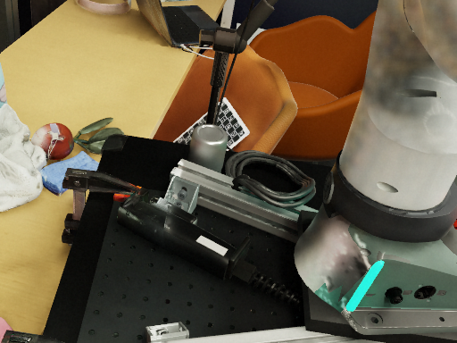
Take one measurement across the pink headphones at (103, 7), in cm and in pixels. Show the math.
Physical span: about 15.3 cm
Edge pixels: (81, 7), (131, 7)
Span in the image = 131 - 81 = 50 px
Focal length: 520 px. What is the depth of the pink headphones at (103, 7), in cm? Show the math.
Depth = focal length * physical span / span in the image = 520 * 15.3 / 50 = 159.1 cm
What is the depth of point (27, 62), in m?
1.329
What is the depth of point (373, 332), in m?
0.546
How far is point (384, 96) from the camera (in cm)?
46.6
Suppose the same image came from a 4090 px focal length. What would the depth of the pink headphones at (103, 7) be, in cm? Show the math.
Depth = focal length * physical span / span in the image = 4090 * 15.3 / 50 = 1251.5 cm
